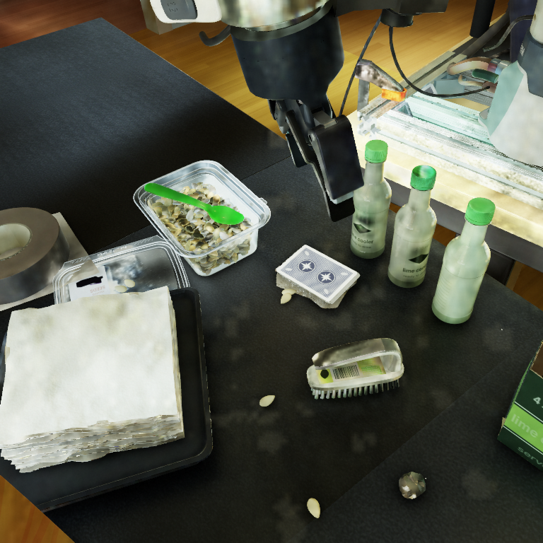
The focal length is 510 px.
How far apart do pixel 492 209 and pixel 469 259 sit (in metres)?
0.061

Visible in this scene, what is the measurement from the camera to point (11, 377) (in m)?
0.503

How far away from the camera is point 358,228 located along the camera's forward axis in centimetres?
66.5

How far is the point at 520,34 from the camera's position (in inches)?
34.40

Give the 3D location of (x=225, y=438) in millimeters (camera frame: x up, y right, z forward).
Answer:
(-175, -48, 532)

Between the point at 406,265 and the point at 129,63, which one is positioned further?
the point at 129,63

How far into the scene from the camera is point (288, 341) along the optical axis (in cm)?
61.1

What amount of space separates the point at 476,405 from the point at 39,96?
1.048 m

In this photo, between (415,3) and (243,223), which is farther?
(243,223)

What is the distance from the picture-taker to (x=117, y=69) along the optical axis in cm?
116.4

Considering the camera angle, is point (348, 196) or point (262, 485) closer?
point (348, 196)

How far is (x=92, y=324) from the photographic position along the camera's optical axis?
0.540 metres

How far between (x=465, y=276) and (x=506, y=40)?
28.23 inches

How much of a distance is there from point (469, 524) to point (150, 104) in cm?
91.9

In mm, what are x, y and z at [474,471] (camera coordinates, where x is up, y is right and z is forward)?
(-193, 196, 492)

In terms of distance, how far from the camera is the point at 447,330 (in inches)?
23.88

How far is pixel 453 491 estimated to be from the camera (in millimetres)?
481
